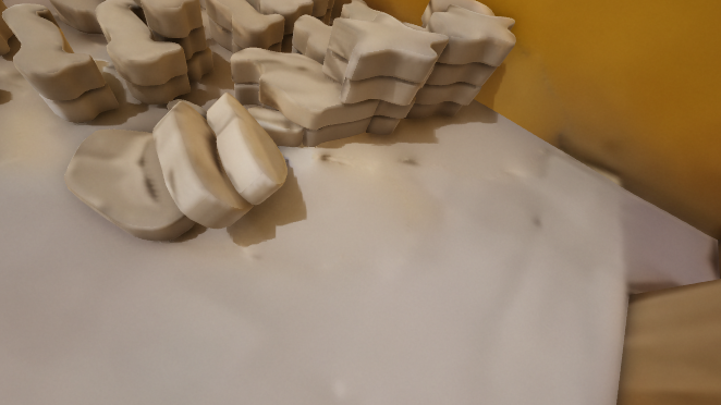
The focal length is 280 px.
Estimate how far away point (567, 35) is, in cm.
23.3
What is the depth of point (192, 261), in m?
0.168
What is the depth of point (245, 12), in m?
0.220
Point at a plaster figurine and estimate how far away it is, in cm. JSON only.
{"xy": [405, 56], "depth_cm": 17.5}
